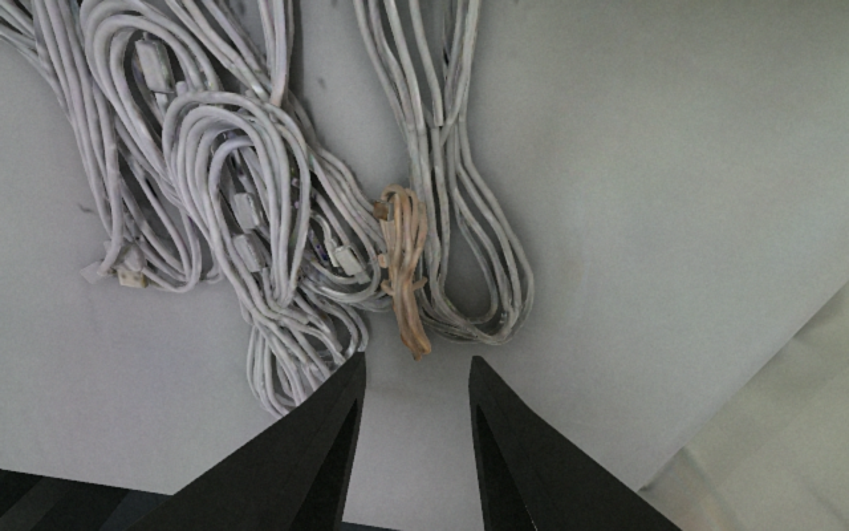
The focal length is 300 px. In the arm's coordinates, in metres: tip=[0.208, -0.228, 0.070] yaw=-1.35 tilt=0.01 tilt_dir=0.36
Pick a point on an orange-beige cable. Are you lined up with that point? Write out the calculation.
Orange-beige cable: pixel (393, 235)
Going straight down, the gripper lands at: (420, 293)
Gap right in the picture ≈ -0.014 m
Gap up in the picture ≈ 0.030 m
Picture right, in the arm's axes = (cos(yaw), sin(yaw)) = (cos(-1.35), sin(-1.35)) = (0.219, -0.976)
Picture up, in the arm's axes = (-sin(yaw), cos(yaw)) = (0.976, 0.219)
Move = gap right × picture right + gap up × picture up = -0.014 × (0.219, -0.976) + 0.030 × (0.976, 0.219) = (0.026, 0.020) m
Target = tip + move = (0.208, -0.228) + (0.026, 0.020) = (0.234, -0.208) m
Length of the move = √(0.026² + 0.020²) = 0.033 m
Lined up (within 0.02 m)? 0.033 ≥ 0.02, so no
